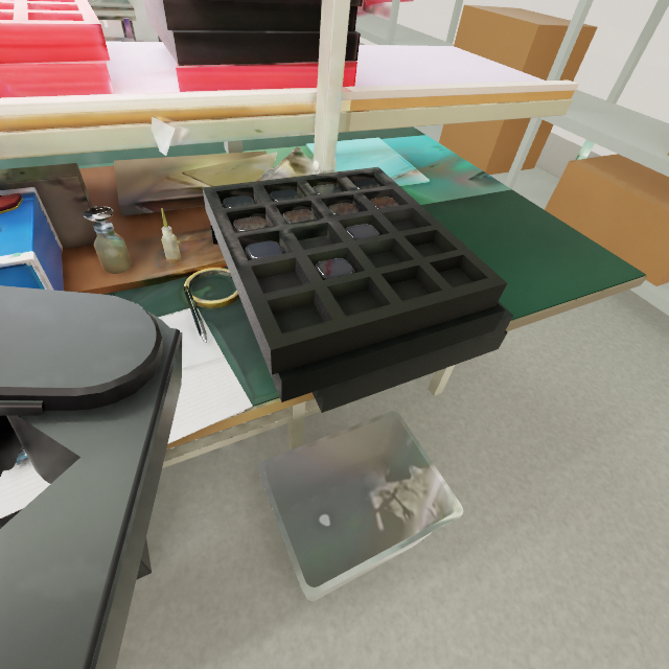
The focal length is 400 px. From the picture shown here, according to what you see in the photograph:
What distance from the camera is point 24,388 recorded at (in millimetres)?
198

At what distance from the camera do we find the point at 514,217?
94.5 cm

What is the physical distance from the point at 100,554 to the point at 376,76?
2.902 ft

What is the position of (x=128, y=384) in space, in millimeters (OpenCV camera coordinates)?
(-115, 28, 221)

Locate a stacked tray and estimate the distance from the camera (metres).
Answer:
(180,48), 0.552 metres

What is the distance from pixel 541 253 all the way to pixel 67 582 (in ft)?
3.009

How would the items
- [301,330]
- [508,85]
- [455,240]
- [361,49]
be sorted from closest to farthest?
[301,330] → [455,240] → [508,85] → [361,49]

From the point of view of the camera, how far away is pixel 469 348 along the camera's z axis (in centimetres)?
57.9

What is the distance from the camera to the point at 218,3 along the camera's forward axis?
0.552 meters

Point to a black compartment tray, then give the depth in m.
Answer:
[282, 306], 0.445 m

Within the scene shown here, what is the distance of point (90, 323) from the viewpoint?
0.236m

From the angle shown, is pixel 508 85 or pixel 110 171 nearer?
pixel 508 85

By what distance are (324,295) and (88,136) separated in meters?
0.391

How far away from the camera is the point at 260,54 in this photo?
60.9 cm

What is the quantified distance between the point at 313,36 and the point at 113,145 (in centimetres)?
35.6

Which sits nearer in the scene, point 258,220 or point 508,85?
point 258,220

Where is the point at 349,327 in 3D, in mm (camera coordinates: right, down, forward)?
(16, -7, 410)

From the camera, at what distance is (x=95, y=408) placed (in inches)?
8.57

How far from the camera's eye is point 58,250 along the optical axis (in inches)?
24.30
